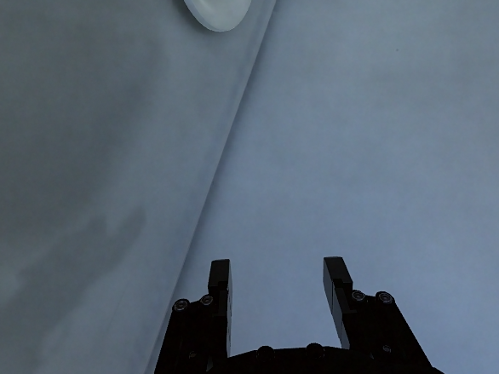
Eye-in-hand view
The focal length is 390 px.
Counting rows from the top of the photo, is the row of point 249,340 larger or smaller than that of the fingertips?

The row number is larger for point 249,340.

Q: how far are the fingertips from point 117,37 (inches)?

Close to 8.8in.

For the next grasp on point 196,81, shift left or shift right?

Left!

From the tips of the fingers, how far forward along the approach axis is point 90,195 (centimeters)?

Estimated 12.1cm.

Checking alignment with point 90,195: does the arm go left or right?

Hmm, left.

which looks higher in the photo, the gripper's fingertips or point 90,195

In the photo, point 90,195 appears higher than the gripper's fingertips.

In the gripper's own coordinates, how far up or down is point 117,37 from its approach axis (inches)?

Move the gripper 3.5in up.

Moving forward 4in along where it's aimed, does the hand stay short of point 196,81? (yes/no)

Yes

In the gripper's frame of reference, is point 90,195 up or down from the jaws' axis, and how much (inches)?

It's 0.9in down in the gripper's frame.

